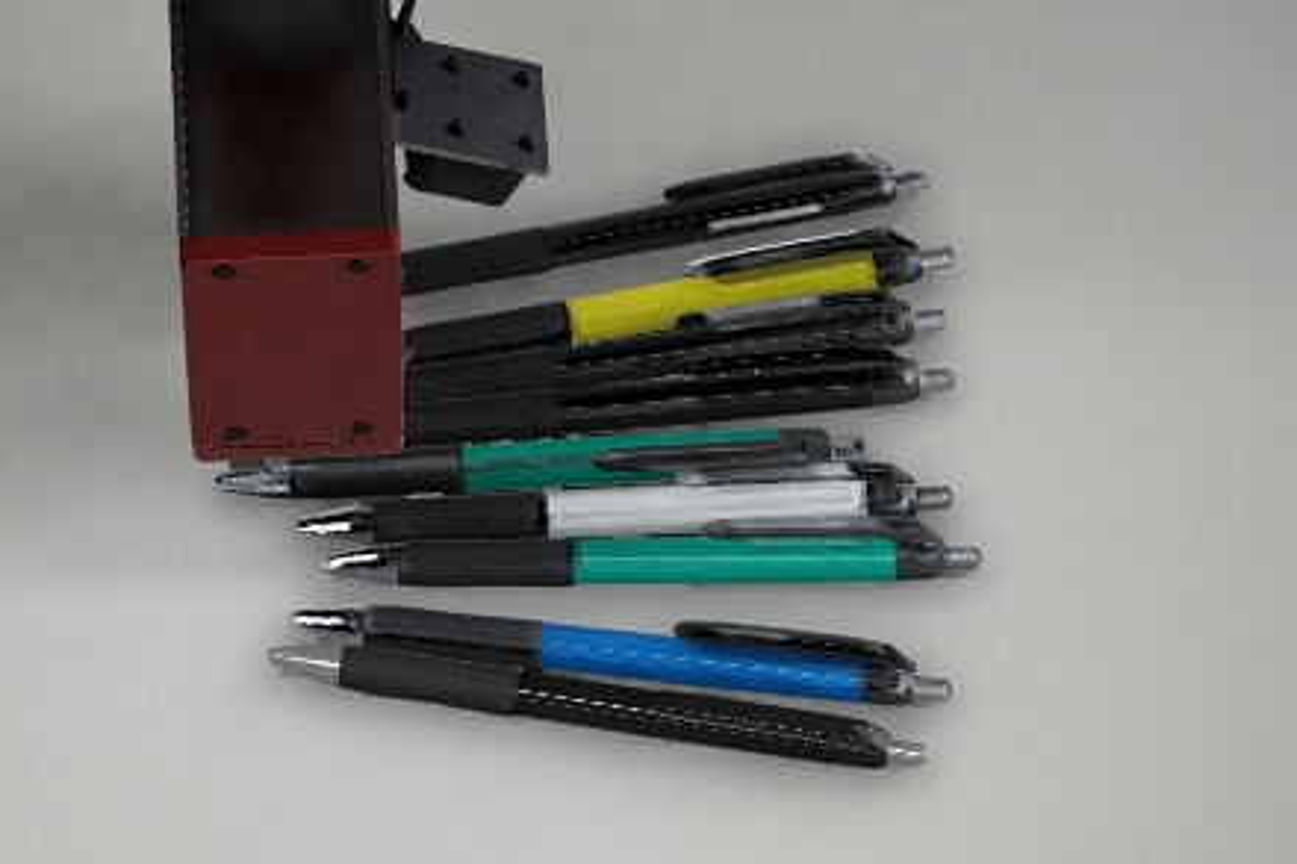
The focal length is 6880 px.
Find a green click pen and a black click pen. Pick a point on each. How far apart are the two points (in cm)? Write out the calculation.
Green click pen: at (369, 470), depth ≈ 152.2 cm
Black click pen: at (794, 735), depth ≈ 147.6 cm
Gap in the image plane ≈ 10.8 cm
Depth gap = 152.2 − 147.6 = 4.6 cm
Distance = √(gap in the image plane² + depth gap²) = √(10.8² + 4.6²) = 11.7 cm
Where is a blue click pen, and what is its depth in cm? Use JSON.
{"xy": [850, 659], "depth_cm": 148.8}
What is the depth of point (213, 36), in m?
1.35
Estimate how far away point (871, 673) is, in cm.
148.7
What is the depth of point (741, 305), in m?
1.54
